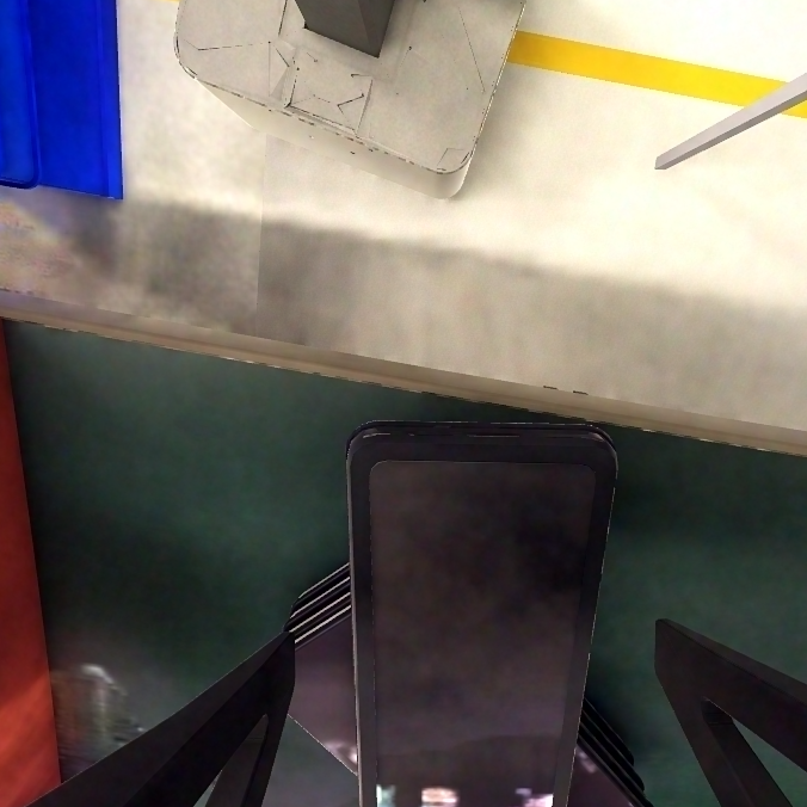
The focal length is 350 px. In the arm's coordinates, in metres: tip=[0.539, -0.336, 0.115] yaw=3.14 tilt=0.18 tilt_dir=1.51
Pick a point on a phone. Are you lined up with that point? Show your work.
Phone: pixel (509, 549)
Going straight down, the gripper lands at: (468, 596)
Offset right in the image ≈ 0.011 m
Offset up in the image ≈ 0.016 m
Image right, in the arm's axes = (cos(yaw), sin(yaw)) = (cos(3.14), sin(3.14)) = (-1.000, 0.002)
Image up, in the arm's axes = (-sin(yaw), cos(yaw)) = (-0.002, -1.000)
Move = offset right × image right + offset up × image up = 0.011 × (-1.000, 0.002) + 0.016 × (-0.002, -1.000) = (-0.011, -0.016) m
Target = tip + move = (0.539, -0.336) + (-0.011, -0.016) = (0.528, -0.352) m
Distance to move = √((-0.011)² + (-0.016)²) = 0.019 m
Lined up (within 0.02 m)? 0.019 < 0.02, so yes
